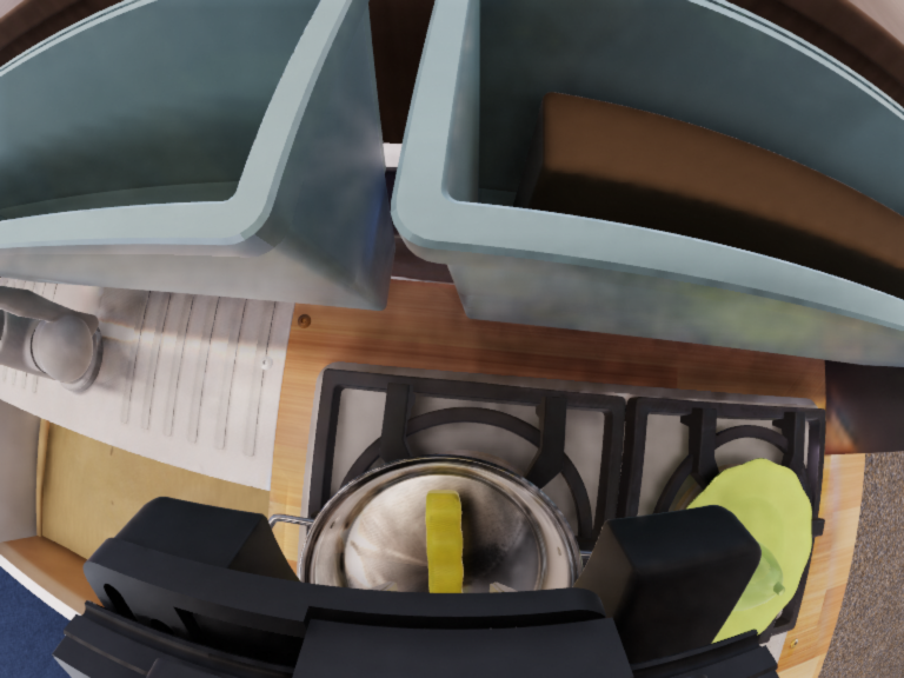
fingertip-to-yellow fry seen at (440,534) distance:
2.3 centimeters.
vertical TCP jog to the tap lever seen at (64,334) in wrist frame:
9.1 centimeters up.
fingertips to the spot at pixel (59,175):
14.5 centimeters left, 16.0 centimeters up, 0.5 centimeters forward.
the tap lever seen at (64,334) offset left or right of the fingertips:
19.1 centimeters left.
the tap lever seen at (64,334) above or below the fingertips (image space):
Above.
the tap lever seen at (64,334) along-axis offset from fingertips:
3.5 centimeters.
